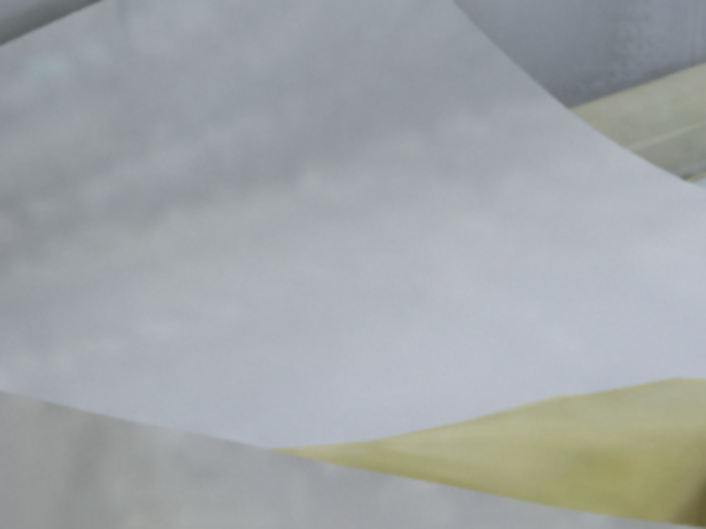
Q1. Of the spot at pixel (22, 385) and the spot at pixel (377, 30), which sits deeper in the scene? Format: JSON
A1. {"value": "spot at pixel (377, 30)"}

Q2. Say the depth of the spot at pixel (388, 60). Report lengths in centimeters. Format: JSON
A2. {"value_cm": 74.0}

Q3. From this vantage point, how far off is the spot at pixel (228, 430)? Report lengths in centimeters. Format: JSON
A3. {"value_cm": 61.6}

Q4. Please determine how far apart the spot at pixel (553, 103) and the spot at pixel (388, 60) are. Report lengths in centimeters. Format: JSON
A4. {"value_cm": 4.1}

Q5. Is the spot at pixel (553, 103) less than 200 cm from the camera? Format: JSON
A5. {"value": true}

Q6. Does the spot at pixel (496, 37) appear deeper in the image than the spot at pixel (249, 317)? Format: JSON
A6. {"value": true}

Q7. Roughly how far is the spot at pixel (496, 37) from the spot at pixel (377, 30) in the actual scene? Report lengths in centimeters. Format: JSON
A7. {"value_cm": 7.1}

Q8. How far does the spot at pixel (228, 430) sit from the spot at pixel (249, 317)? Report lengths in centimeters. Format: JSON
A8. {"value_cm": 5.8}

